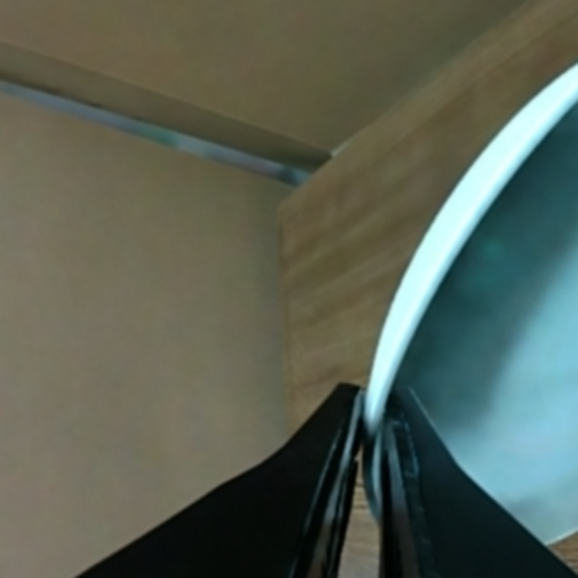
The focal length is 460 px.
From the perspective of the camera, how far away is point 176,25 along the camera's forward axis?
410 mm

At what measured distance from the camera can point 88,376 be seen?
448mm

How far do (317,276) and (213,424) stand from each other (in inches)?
8.27

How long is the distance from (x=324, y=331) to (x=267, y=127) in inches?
11.36

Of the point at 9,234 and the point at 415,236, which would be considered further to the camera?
the point at 9,234

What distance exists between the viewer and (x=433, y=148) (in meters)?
0.39

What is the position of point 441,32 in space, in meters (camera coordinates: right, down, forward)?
(0.149, -0.262, 0.395)

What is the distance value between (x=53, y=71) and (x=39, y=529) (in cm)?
50.8

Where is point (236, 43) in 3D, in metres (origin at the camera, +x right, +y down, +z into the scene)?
(-0.066, -0.255, 0.434)

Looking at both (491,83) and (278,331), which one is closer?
(491,83)

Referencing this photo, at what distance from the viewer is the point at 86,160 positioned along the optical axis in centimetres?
51.0

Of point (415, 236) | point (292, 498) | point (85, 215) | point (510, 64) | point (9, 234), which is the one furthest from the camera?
point (85, 215)

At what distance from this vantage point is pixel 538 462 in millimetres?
136

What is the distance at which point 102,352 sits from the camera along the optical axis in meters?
0.47

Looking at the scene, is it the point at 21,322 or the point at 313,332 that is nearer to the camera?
the point at 21,322

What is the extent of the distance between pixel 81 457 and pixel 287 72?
1.537 feet

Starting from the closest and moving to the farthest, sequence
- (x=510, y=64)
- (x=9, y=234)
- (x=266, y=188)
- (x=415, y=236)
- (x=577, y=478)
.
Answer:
(x=577, y=478) < (x=510, y=64) < (x=415, y=236) < (x=9, y=234) < (x=266, y=188)

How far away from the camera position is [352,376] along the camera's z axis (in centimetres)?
45.2

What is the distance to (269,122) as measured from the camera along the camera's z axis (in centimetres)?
58.3

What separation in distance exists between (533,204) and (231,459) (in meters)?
0.48

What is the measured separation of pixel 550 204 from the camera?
0.273ft

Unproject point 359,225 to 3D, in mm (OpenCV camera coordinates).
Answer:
(74, -67, 477)

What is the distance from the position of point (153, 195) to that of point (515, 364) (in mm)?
521
